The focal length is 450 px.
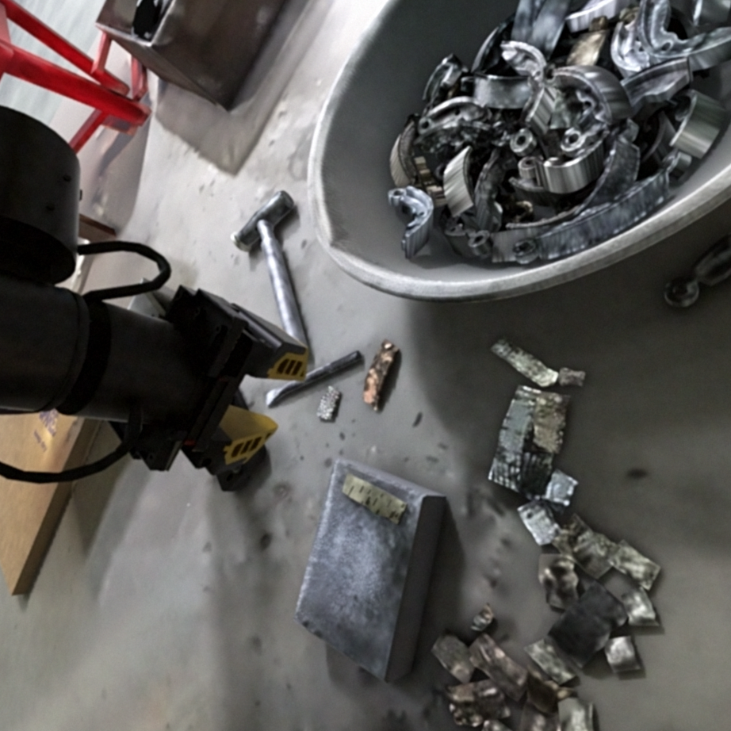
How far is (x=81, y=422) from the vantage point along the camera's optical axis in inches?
28.13

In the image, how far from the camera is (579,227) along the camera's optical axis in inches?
11.14

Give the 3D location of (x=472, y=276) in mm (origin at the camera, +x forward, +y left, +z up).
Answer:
(314, -75, 62)

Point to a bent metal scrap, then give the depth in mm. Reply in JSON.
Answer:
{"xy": [698, 54], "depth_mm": 270}

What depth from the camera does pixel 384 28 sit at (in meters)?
0.406

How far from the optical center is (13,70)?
69.3 cm

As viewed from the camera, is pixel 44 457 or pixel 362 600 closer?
pixel 362 600

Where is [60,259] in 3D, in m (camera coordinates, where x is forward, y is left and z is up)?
(0.212, 0.142, 0.049)

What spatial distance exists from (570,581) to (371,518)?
0.457ft

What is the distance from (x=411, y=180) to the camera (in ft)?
1.284

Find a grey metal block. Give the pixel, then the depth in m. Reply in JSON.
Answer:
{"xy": [380, 572], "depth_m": 0.320}

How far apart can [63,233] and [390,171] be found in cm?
29.1

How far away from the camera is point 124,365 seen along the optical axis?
20.5cm

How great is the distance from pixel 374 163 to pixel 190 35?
1.500ft

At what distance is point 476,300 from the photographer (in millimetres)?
251

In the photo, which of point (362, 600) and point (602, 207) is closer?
point (602, 207)

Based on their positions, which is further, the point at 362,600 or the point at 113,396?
the point at 362,600

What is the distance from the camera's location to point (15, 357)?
0.567ft

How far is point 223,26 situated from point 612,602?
83.5cm
